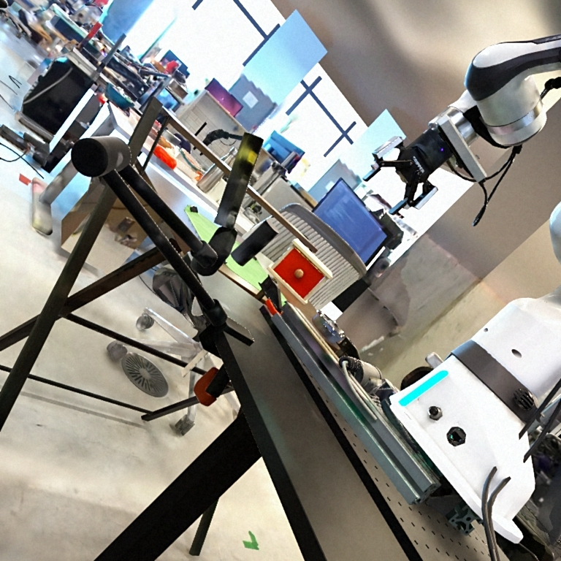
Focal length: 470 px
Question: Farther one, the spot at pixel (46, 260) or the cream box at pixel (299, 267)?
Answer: the spot at pixel (46, 260)

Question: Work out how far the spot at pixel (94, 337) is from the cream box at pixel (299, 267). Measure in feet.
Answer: 3 feet

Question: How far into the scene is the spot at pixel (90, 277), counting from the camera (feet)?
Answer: 7 feet

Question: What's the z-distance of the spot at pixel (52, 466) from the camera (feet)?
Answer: 4 feet

